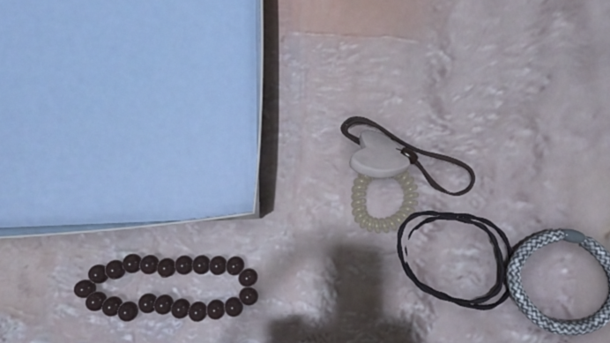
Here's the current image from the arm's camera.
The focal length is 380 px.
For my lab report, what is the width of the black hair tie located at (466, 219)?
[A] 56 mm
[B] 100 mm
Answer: A
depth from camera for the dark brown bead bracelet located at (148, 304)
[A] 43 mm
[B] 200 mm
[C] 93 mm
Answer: B
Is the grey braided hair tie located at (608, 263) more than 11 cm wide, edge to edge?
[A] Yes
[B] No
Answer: B
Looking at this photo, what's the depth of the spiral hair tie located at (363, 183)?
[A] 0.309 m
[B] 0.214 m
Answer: B
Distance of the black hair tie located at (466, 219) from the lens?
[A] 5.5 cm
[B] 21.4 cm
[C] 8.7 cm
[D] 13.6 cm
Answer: B
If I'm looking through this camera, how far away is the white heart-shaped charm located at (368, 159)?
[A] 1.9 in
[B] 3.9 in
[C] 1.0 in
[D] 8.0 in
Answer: D
